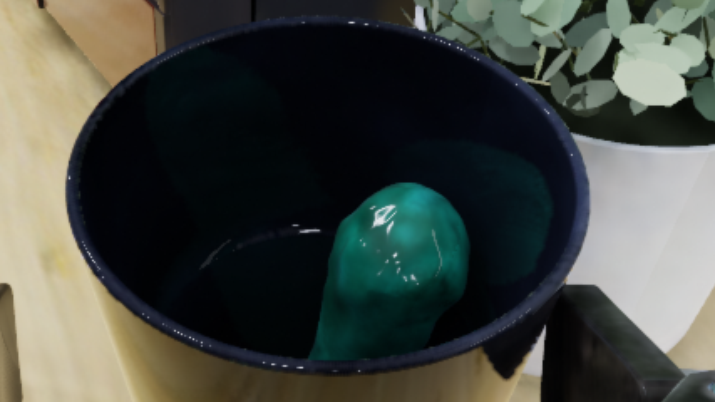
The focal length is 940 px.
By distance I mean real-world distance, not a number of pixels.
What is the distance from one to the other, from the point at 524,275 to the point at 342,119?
0.046 metres

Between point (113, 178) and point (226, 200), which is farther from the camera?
point (226, 200)

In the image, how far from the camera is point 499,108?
0.162 metres

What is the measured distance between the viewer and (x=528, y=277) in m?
0.159

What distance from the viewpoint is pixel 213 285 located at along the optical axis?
0.627 ft

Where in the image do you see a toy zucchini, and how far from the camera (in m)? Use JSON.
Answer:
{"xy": [377, 268], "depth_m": 0.163}

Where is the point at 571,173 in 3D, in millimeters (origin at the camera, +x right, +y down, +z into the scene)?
(31, -4, 143)

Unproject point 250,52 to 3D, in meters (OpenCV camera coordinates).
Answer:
(-0.019, -0.026, 0.168)

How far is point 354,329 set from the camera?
17.1cm

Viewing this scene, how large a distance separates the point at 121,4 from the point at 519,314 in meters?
0.200

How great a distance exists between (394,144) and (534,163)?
0.033 metres

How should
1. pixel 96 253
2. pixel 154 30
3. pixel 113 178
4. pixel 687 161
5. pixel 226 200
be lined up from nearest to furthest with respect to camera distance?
1. pixel 96 253
2. pixel 113 178
3. pixel 226 200
4. pixel 687 161
5. pixel 154 30

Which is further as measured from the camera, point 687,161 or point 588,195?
point 687,161

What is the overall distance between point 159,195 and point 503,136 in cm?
6.2

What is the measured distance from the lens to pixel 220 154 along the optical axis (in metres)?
0.178

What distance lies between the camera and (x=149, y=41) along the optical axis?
0.903 ft

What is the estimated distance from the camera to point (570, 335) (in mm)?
138

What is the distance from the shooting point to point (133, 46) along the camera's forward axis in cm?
28.8
